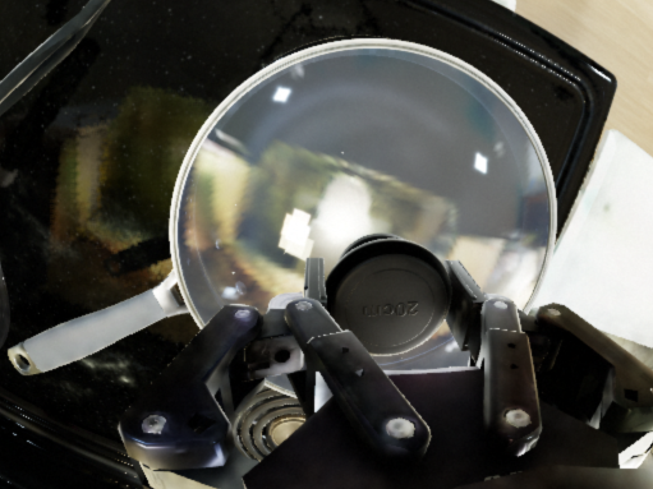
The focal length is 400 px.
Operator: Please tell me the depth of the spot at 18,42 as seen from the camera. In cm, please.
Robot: around 23.1 centimeters
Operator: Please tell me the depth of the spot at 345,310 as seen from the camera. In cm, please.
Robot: around 14.8 centimeters
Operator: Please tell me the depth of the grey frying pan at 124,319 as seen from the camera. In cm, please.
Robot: around 23.5 centimeters
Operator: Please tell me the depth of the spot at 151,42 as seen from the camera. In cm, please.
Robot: around 24.2 centimeters
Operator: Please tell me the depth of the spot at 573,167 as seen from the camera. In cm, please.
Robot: around 27.5 centimeters
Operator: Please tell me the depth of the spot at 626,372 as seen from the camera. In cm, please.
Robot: around 8.5 centimeters
